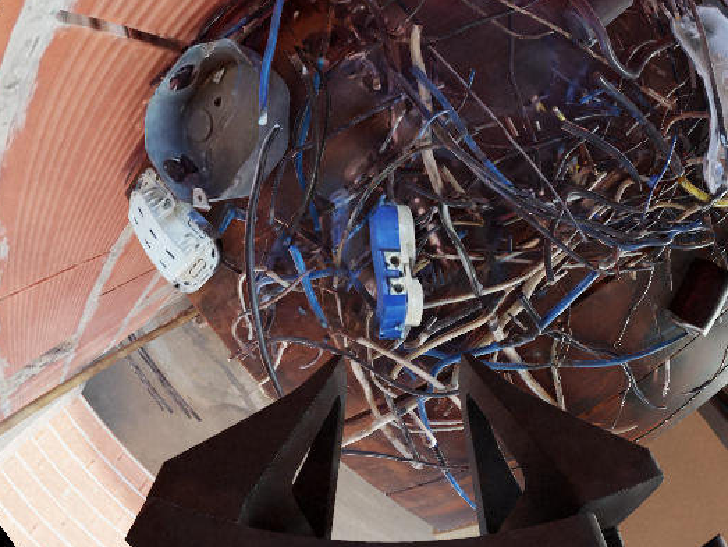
[request] Point (391, 336) and point (320, 394): which of them is farther from the lens?
[reply] point (391, 336)
[request] Quick one: point (192, 103) nearer the lens than point (446, 138)?
[reply] no
[request] farther from camera: the white outlet block at (159, 217) or point (499, 512)?
[reply] the white outlet block at (159, 217)
[request] How far apart, point to point, are point (192, 103) and the white outlet block at (159, 217) (cm)?
[reply] 8.3 cm
[request] From where this photo was taken, how far away is point (478, 205) (cm)?
[reply] 17.1 cm
